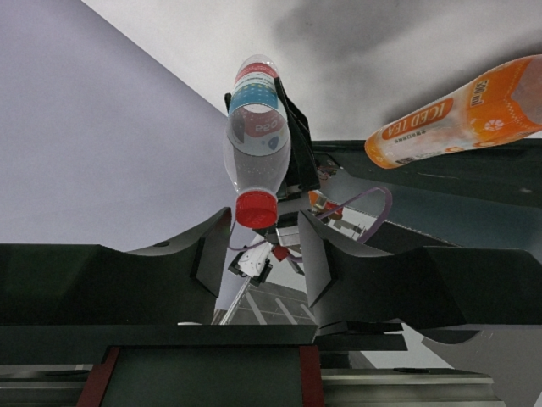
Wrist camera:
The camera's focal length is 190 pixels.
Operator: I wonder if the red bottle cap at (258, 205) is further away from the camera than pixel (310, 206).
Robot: No
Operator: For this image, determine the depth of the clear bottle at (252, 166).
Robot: 14.3 cm
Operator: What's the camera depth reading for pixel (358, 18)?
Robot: 18.9 cm
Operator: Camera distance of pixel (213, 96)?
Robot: 58.8 cm
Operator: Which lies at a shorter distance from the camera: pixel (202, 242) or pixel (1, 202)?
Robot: Pixel (202, 242)
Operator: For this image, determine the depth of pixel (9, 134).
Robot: 49.2 cm
